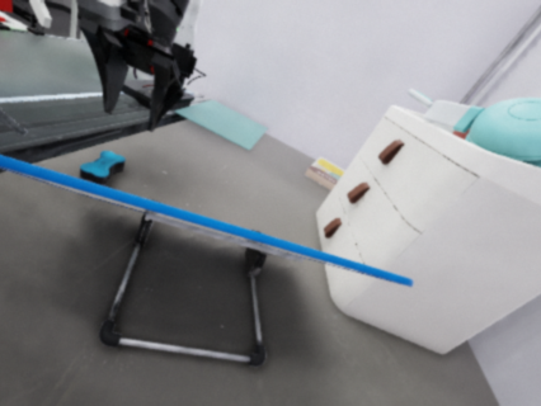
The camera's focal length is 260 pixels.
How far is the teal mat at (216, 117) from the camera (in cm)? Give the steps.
Real size ≈ 24.1 cm
Edge pixels: (192, 105), (258, 139)
Apparent size = √((258 - 192)² + (139 - 105)²) = 74 px
Distance = focal length · real size / apparent size = 260 · 24.1 / 74 = 84.7 cm
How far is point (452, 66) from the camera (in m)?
0.772
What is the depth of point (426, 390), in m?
0.319
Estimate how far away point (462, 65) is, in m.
0.764
